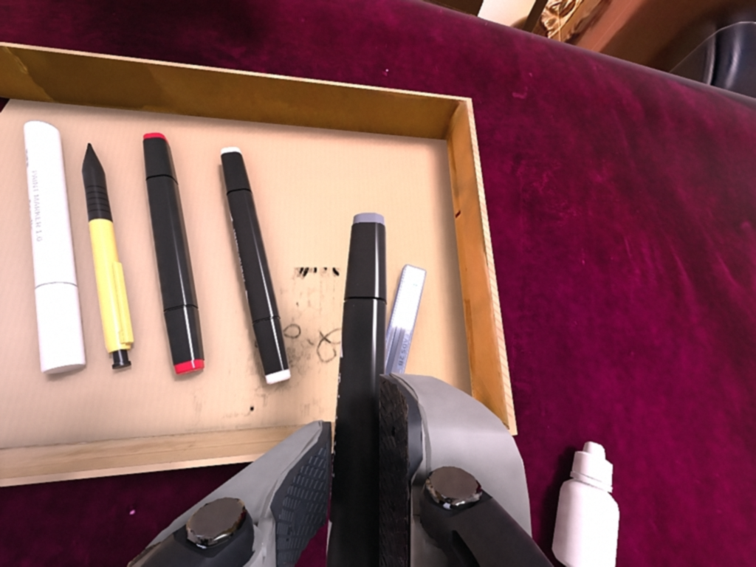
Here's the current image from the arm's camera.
How should I move — left/right, up/down — so the gripper aims at the black marker at (x=158, y=190)?

12.0cm left and 9.4cm up

How should I move — left/right, up/down — so the gripper aims at the small white dropper bottle at (x=591, y=506)?

11.6cm right and 7.1cm down

How should I move — left/right, up/down — so the gripper aims at the white paint marker at (x=45, y=138)?

18.5cm left and 12.4cm up

How much more must the gripper move forward for its fingers to be level with the white paint marker at (x=45, y=138)?

9.2cm

